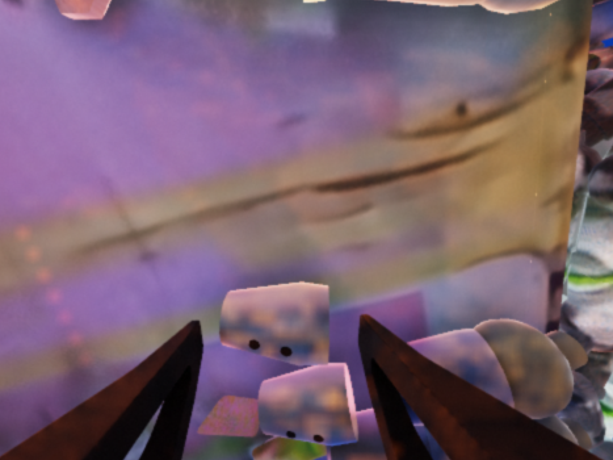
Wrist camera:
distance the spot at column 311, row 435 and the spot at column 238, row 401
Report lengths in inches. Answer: 1.6 inches
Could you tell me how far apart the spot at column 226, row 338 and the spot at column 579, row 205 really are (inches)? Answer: 8.9 inches
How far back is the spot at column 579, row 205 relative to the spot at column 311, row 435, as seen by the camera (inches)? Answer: 2.5 inches
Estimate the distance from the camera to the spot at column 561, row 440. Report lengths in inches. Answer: 2.2 inches
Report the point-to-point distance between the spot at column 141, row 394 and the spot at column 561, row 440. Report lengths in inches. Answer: 3.1 inches
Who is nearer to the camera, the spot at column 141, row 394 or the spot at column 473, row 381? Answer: The spot at column 141, row 394
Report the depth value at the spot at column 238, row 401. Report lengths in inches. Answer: 5.9 inches
